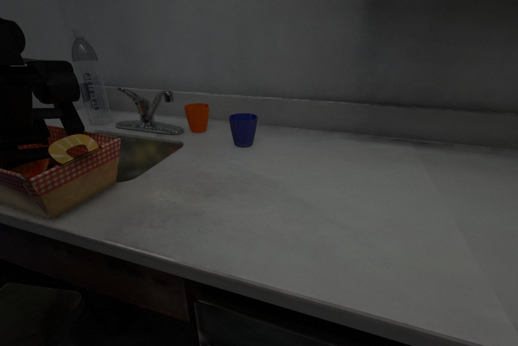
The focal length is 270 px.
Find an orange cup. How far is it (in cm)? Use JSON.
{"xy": [198, 122], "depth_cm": 82.7}
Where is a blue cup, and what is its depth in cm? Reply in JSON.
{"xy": [240, 132], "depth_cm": 71.1}
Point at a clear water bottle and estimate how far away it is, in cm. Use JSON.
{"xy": [98, 95], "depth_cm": 88.6}
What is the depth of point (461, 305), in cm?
31.0
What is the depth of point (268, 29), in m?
0.795
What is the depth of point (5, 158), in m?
0.453
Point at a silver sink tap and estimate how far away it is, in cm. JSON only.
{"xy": [169, 99], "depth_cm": 68.9}
